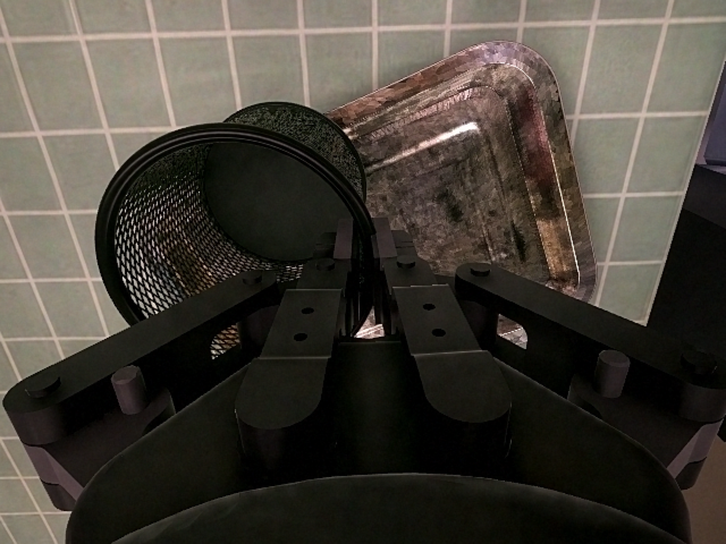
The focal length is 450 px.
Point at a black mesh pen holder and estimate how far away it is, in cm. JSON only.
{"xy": [294, 172], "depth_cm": 22.2}
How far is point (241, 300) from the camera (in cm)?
10.2
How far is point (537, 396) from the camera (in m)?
0.07
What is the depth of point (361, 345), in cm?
8.7
